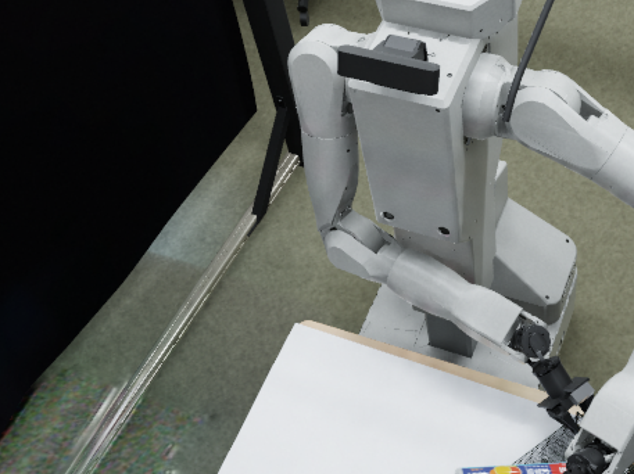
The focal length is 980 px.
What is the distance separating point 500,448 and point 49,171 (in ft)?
4.298

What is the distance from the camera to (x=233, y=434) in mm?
2812

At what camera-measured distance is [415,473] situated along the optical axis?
2.022 m

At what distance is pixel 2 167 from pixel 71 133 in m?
0.215

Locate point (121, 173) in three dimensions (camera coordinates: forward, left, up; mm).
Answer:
(2770, 543, 176)

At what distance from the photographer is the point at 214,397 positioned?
2.889m

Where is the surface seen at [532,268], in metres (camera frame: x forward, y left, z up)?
(2.474, -0.551, -0.080)

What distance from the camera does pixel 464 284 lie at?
1.978 m

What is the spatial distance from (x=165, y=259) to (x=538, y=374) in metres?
1.584

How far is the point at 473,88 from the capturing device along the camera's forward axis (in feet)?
5.547

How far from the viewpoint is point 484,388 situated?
2099 mm

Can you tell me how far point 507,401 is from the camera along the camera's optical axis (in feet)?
6.806

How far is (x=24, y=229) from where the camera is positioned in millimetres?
2548

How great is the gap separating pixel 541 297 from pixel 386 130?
91.8 cm

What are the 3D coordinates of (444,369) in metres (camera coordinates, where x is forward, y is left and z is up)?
(2.170, -0.286, -0.296)

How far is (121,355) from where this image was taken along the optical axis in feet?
9.917

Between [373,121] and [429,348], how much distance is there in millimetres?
1007

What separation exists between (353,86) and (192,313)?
4.853 feet
